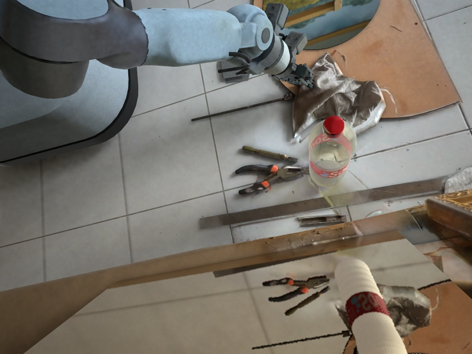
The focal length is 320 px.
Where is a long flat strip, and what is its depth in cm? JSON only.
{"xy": [431, 185], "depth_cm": 73.7}
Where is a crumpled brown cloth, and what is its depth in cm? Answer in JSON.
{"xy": [364, 97], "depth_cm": 78.2}
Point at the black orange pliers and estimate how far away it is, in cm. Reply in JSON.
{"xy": [274, 172], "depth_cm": 83.4}
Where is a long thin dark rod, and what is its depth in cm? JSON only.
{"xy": [288, 97], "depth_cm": 86.7}
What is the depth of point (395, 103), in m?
0.790
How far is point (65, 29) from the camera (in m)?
0.311
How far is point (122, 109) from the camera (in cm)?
90.5
